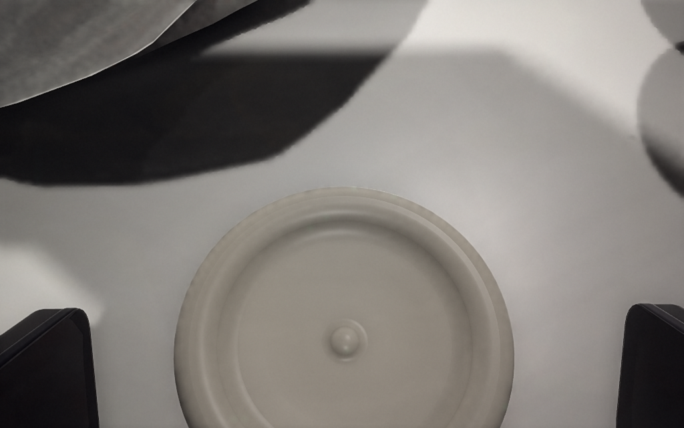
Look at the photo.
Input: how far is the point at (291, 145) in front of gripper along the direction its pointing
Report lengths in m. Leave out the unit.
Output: 0.051
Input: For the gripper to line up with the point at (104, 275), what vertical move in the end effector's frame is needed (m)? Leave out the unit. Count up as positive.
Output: 0.002
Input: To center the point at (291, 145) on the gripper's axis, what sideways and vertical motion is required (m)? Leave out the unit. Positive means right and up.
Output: [-0.014, 0.027]
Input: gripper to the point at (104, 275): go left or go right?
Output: left
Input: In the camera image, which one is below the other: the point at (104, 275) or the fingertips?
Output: The fingertips.
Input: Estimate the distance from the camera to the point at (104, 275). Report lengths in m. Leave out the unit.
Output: 0.130
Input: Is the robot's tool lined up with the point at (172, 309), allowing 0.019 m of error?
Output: Nope.
